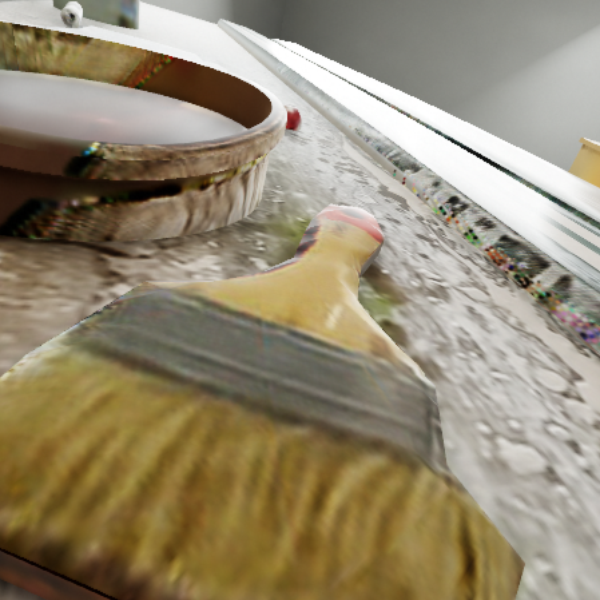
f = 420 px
Q: Which is farther away in this picture, the spot at x=136, y=71 or the yellow paint brush located at x=312, y=524?
A: Comparing the yellow paint brush located at x=312, y=524 and the spot at x=136, y=71, the more distant object is the spot at x=136, y=71.
Q: Where along the depth axis is the spot at x=54, y=230, counting from the camera?
A: The distance between the lens and the spot at x=54, y=230 is 15.7 cm.
Q: Which one's nearer, the spot at x=56, y=230 or the spot at x=143, y=401?
A: Of the spot at x=56, y=230 and the spot at x=143, y=401, the one in front from the camera's view is the spot at x=143, y=401.
